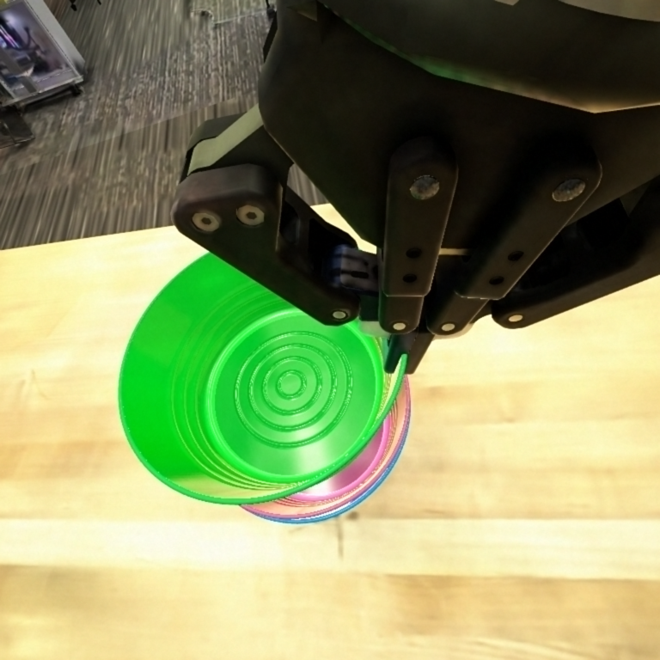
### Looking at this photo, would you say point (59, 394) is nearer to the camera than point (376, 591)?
nope

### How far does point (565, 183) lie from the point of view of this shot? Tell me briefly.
71 mm.

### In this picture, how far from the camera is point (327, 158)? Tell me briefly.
I'd estimate 76 mm.

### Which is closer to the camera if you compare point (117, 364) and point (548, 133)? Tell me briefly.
It's point (548, 133).

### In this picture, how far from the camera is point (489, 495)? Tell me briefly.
About 231 mm from the camera.

